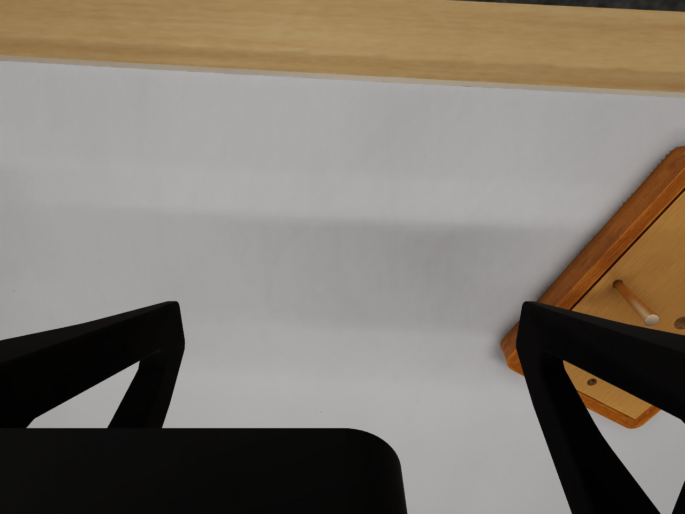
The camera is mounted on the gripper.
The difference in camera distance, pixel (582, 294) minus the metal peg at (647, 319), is 4.0 cm.
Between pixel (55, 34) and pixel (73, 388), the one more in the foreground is pixel (73, 388).
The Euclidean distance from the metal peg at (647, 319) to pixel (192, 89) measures 28.0 cm.
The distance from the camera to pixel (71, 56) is 29.0 cm.
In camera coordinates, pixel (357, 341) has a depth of 35.1 cm.
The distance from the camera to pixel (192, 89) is 27.5 cm.
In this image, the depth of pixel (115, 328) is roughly 9.3 cm.
